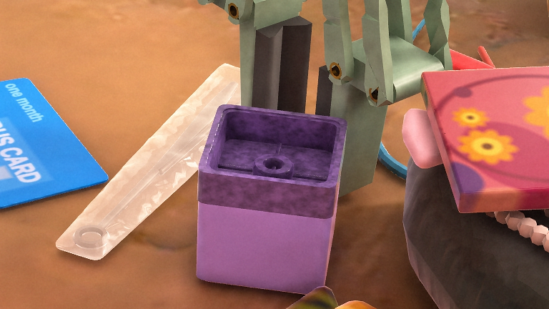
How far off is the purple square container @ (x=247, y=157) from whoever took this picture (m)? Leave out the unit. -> 0.496
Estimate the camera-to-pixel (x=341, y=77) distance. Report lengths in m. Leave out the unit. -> 0.492
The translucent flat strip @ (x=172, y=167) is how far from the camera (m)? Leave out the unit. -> 0.537
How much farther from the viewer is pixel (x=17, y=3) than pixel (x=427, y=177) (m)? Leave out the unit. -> 0.188
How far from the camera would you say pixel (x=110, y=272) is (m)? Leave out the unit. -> 0.492
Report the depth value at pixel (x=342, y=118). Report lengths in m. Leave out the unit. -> 0.506
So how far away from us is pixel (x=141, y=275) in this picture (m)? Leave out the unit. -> 0.492
